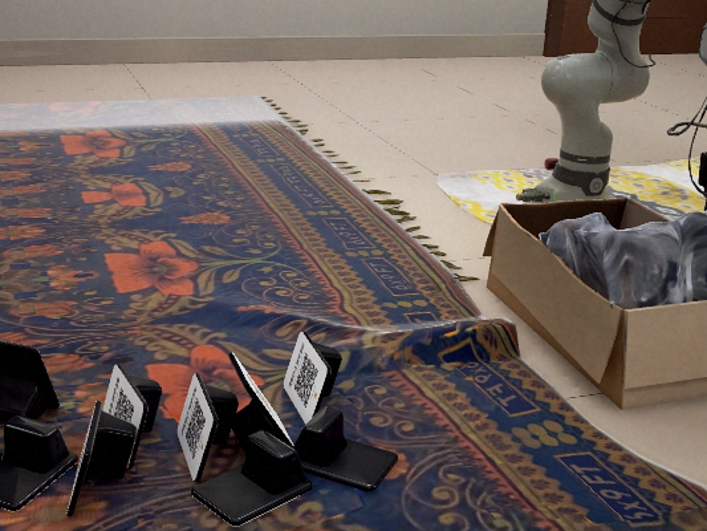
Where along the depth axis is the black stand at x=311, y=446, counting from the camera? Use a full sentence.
From the lens, the black stand at x=311, y=446 is about 1.36 metres away.
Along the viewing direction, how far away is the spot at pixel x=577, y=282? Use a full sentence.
Measured from the camera, the spot at pixel x=577, y=282 is 1.62 metres away.
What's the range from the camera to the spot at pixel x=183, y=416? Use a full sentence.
The picture puts the spot at pixel x=183, y=416 at a depth of 1.43 metres.
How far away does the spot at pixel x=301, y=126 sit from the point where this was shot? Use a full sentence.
The range from the camera to the spot at pixel x=301, y=126 is 3.14 metres.
